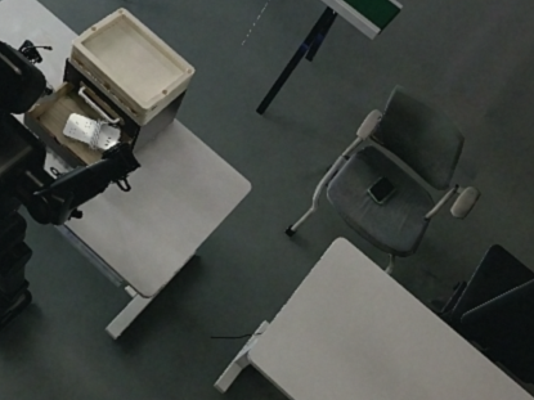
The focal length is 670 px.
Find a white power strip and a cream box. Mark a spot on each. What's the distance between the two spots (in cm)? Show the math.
White power strip: at (76, 127), depth ≈ 233.0 cm
Cream box: at (149, 71), depth ≈ 223.7 cm
Gap in the image plane ≈ 31.9 cm
Depth gap = 233.0 − 223.7 = 9.3 cm
Total distance = √(gap in the image plane² + depth gap²) = √(31.9² + 9.3²) = 33.2 cm
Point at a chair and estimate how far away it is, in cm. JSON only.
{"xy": [394, 221], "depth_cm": 290.4}
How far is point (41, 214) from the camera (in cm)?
161.3
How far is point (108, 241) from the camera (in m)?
2.21
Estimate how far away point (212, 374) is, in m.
2.84
